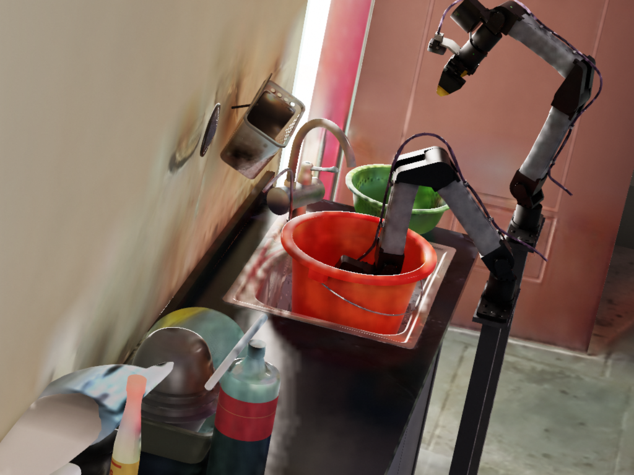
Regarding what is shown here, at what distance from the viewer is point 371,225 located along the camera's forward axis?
464.9 centimetres

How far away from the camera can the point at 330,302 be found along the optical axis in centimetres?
442.5

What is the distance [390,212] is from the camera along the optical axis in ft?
14.648

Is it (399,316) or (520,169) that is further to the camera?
(520,169)

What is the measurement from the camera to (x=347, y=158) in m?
4.586

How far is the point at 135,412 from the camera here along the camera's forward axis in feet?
11.049

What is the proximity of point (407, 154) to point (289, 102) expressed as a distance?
284mm

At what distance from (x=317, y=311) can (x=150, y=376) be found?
3.157 feet

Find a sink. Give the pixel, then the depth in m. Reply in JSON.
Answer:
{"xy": [266, 256], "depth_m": 4.643}

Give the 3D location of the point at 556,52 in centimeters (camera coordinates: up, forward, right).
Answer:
(43.9, 480.1, 56.9)

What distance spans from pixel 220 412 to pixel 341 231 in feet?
3.631

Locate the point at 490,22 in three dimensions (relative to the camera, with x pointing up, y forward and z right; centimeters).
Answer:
(51.4, 483.5, 41.4)

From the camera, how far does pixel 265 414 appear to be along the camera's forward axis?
3.604m

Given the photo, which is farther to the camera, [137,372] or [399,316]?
[399,316]

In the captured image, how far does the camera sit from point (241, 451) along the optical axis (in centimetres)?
362.2

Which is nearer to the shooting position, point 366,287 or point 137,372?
point 137,372

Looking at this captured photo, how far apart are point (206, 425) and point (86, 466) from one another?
486 millimetres

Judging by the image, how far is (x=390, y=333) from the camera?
4512 millimetres

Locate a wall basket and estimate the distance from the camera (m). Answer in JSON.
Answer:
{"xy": [246, 153], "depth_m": 4.326}
